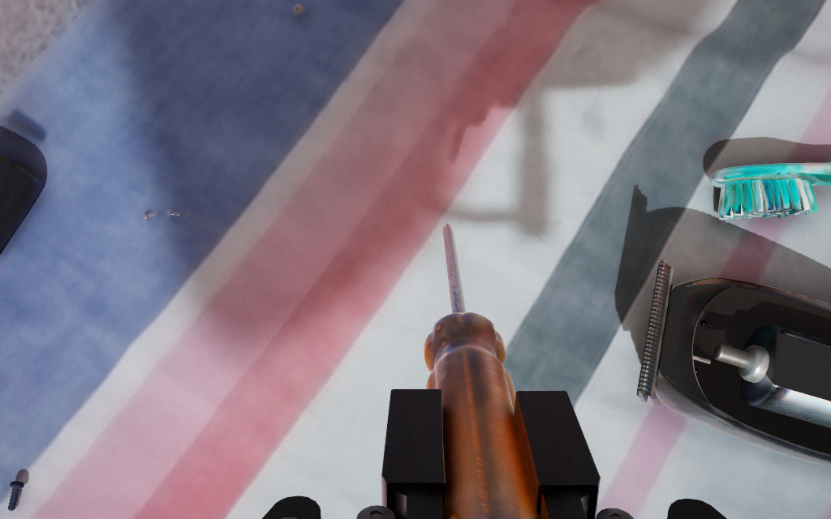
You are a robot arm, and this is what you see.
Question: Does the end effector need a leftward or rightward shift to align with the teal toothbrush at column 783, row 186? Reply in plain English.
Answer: The answer is right.

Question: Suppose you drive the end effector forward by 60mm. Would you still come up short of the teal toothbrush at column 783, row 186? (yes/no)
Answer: yes

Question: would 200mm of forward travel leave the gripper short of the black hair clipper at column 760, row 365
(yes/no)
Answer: no

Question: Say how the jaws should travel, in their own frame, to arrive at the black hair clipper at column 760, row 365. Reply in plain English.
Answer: Move 86mm to the right, 40mm down and 89mm forward.

